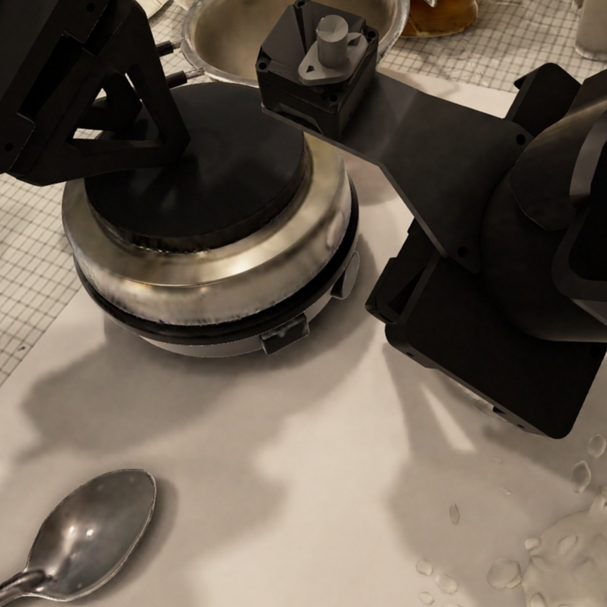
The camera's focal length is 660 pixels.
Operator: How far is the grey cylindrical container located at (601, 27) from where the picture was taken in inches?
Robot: Around 15.3 in.
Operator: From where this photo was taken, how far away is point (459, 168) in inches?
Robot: I'd say 7.5 in.
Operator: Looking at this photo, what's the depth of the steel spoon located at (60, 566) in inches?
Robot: Roughly 10.3 in.
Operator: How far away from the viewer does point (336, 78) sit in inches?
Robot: I'd say 6.5 in.
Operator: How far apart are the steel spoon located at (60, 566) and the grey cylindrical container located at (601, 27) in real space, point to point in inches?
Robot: It's about 15.8 in.
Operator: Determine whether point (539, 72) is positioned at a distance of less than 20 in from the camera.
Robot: Yes
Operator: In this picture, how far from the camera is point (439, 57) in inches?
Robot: Estimated at 16.8 in.
